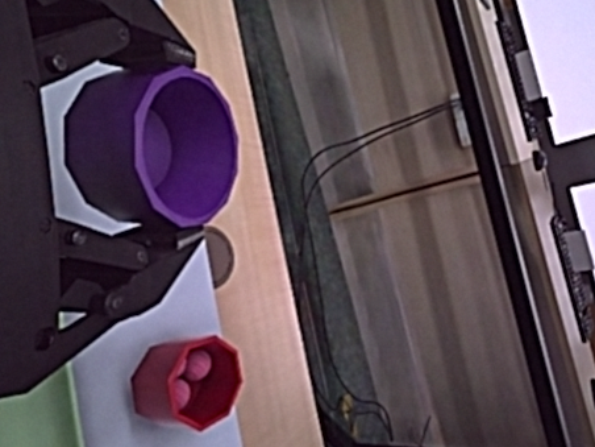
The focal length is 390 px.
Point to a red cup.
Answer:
(203, 402)

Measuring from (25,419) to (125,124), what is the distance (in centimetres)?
16.2

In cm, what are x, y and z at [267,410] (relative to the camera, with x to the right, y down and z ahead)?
(-2.4, 15.7, 33.8)

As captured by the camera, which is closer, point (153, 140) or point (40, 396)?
point (153, 140)

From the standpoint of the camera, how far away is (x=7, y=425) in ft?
0.642

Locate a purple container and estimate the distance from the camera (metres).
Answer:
(152, 156), 0.167 metres

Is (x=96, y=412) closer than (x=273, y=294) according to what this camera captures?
Yes

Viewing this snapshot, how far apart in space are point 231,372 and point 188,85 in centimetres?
17.7

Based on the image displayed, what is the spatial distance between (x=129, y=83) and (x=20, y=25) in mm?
71

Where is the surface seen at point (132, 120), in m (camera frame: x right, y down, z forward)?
(-0.050, -0.032, 0.124)

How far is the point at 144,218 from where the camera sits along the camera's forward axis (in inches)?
5.74

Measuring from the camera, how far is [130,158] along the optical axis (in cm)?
12.5

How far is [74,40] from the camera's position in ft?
0.303

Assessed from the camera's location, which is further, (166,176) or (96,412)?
(96,412)

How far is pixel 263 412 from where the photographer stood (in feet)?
1.097

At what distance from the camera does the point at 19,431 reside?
0.651 feet

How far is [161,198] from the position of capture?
0.537 ft

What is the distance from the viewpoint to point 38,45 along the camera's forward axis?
0.084 metres

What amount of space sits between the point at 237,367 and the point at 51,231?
19.8 cm
